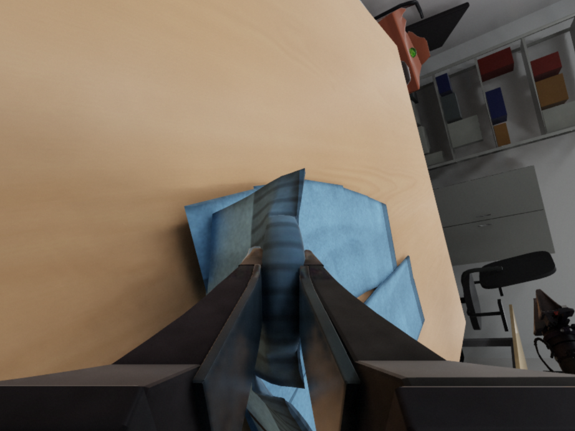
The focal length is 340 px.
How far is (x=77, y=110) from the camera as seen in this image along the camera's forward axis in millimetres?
159

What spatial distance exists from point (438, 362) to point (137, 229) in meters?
0.153

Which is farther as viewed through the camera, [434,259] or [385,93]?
[434,259]

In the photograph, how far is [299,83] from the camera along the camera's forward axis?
1.213 ft

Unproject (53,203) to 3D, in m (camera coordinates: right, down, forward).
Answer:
(-0.097, -0.005, 0.142)

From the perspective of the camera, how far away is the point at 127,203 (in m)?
0.170

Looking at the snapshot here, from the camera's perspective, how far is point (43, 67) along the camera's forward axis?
15.1 centimetres

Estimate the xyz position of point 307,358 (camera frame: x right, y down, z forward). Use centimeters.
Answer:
(0.5, 3.7, 8.8)

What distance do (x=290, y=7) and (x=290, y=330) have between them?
40.1cm

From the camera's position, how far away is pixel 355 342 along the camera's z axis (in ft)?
0.212

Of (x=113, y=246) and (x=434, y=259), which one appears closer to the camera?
(x=113, y=246)

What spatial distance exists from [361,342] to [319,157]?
31.9 cm

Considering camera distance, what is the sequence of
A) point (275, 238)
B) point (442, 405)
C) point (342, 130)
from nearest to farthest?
point (442, 405)
point (275, 238)
point (342, 130)

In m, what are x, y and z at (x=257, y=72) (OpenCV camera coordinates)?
(-0.026, -0.124, 0.301)

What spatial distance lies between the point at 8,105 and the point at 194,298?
0.120 m

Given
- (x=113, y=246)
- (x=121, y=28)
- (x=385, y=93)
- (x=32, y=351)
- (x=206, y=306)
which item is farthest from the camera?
(x=385, y=93)

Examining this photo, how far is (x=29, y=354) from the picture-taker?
124 mm

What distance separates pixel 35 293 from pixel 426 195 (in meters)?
0.865

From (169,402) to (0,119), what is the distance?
14.2cm

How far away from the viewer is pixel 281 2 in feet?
1.230

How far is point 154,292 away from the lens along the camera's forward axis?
171 mm

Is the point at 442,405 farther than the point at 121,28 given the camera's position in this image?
No

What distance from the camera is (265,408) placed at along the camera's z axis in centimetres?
15.6
